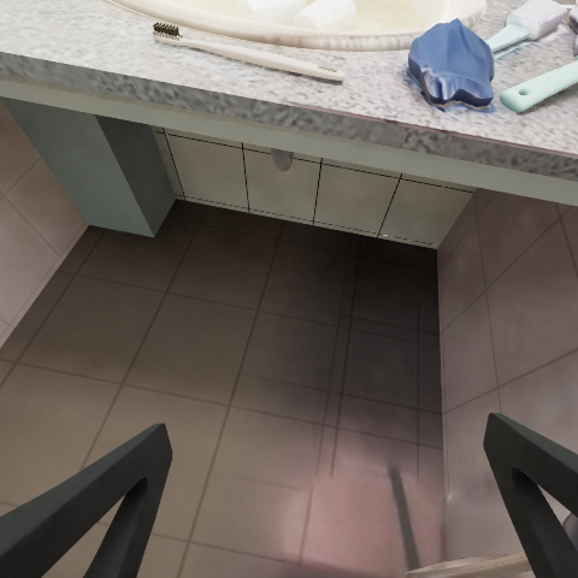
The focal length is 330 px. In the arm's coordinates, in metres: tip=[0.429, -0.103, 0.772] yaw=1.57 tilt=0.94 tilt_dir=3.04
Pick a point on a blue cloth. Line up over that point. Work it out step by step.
Blue cloth: pixel (442, 57)
Going straight down, the gripper lands at: (283, 485)
Gap right in the image ≈ 0.121 m
Gap up in the image ≈ 0.309 m
Image right, in the arm's axes = (cos(yaw), sin(yaw)) = (cos(1.57), sin(1.57)) = (0.001, 1.000)
Image up, in the arm's axes = (-sin(yaw), cos(yaw)) = (-1.000, 0.001)
Move = gap right * image right + gap up * image up = 0.121 * (0.001, 1.000) + 0.309 * (-1.000, 0.001) = (-0.309, 0.121) m
New position = tip + move = (0.429, -0.103) + (-0.309, 0.121) = (0.120, 0.018) m
Length of the move = sqrt((-0.309)^2 + 0.121^2) = 0.332 m
Lined up before the move (within 0.02 m)? 0.332 >= 0.02, so no
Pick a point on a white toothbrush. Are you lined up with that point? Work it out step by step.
White toothbrush: pixel (278, 60)
Going straight down, the gripper lands at: (283, 485)
Gap right in the image ≈ -0.023 m
Gap up in the image ≈ 0.313 m
Image right, in the arm's axes = (cos(yaw), sin(yaw)) = (cos(1.57), sin(1.57)) = (0.001, 1.000)
Image up, in the arm's axes = (-sin(yaw), cos(yaw)) = (-1.000, 0.001)
Move = gap right * image right + gap up * image up = -0.023 * (0.001, 1.000) + 0.313 * (-1.000, 0.001) = (-0.313, -0.023) m
New position = tip + move = (0.429, -0.103) + (-0.313, -0.023) = (0.116, -0.126) m
Length of the move = sqrt((-0.313)^2 + (-0.023)^2) = 0.314 m
Lined up (within 0.02 m)? 0.314 >= 0.02, so no
